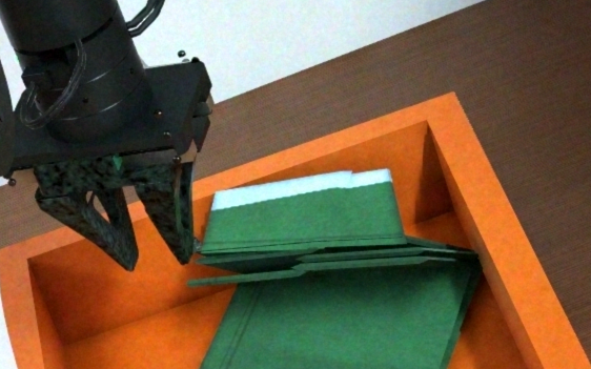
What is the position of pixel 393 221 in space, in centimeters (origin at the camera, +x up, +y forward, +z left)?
(-2.1, 149.3, -5.6)

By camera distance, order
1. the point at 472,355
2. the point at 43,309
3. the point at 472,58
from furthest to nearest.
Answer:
1. the point at 472,58
2. the point at 43,309
3. the point at 472,355

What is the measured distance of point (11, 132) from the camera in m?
1.050

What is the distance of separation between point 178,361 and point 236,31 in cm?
32.0

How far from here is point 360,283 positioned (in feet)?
5.035

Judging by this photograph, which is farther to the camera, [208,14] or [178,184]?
[208,14]

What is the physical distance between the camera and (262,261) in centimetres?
152.2

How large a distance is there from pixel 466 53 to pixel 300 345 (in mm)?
342

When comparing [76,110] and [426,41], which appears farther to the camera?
[426,41]

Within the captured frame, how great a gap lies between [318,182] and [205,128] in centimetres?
21.6

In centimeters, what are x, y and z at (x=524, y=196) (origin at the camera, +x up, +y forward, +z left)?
(-0.7, 159.7, -13.8)

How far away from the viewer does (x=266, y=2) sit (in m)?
1.784

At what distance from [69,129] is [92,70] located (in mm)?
37

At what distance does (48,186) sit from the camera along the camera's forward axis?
1.326 meters

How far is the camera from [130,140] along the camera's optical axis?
130.1cm

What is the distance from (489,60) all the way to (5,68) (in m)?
0.322

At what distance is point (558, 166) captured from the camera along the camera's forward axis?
1613 mm

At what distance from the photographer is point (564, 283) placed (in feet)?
4.943

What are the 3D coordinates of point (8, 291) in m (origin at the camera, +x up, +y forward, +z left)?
(-0.062, 1.537, 0.167)

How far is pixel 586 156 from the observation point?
161.4cm

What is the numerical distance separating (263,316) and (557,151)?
22.5 centimetres

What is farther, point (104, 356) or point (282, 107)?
point (282, 107)

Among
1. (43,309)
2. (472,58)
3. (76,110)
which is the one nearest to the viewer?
(76,110)
